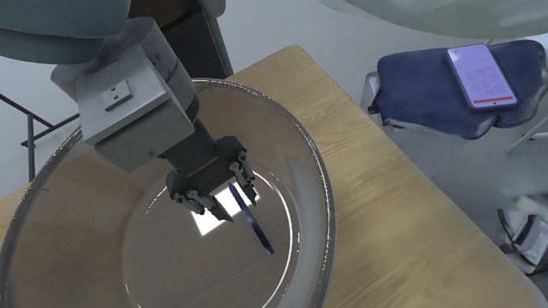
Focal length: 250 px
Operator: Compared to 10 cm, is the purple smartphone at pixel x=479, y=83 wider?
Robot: no
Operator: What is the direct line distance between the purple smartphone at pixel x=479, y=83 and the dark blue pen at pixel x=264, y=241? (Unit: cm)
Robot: 50.5 cm
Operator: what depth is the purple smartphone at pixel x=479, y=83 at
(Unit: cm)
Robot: 47.3 cm
